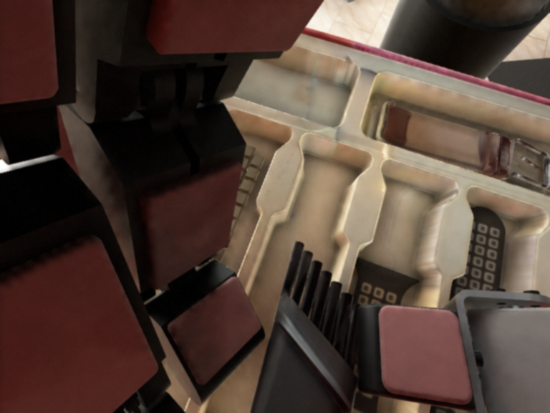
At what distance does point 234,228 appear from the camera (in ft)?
0.484

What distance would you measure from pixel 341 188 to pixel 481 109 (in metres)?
0.093

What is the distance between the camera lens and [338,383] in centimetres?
7.8

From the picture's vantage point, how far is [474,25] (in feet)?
1.029

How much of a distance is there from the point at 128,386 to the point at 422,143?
169mm

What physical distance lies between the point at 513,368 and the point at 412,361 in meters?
0.025

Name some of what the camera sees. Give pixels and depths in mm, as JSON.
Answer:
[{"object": "black brush nozzle", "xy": [318, 355], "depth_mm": 82}]

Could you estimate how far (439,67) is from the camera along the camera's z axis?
0.519 ft

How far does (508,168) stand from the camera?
149 mm

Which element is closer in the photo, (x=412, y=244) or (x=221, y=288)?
(x=221, y=288)

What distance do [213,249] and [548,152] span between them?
7.94 inches

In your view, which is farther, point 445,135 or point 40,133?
point 445,135

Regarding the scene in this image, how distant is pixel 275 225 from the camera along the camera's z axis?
150 millimetres

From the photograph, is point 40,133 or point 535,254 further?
point 535,254

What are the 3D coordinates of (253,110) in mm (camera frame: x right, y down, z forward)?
(-12, -53, 152)

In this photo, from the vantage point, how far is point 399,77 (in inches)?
6.26

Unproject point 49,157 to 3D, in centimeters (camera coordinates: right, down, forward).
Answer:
(-3.4, -0.7, 4.2)

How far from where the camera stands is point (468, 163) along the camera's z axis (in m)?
0.155
